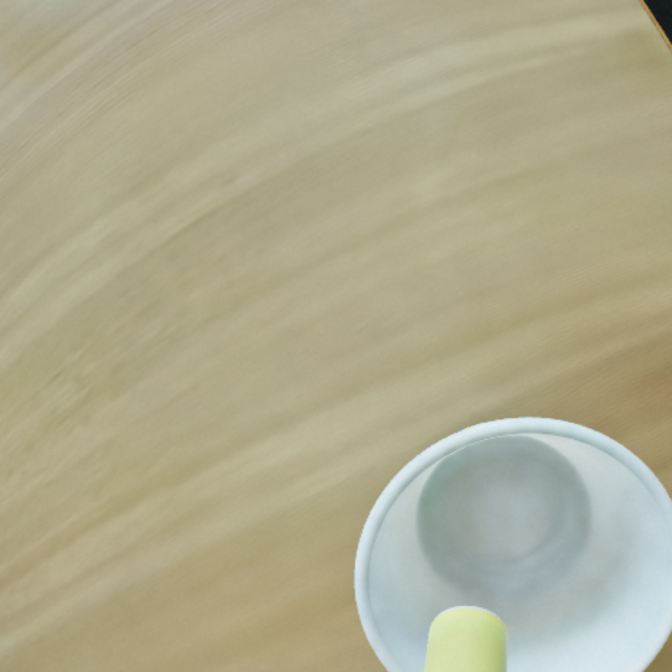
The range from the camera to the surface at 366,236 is 235 mm.
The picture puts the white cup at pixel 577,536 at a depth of 196 mm.
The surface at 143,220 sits 260 mm from the camera.
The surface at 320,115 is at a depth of 243 mm.
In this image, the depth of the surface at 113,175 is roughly 266 mm.
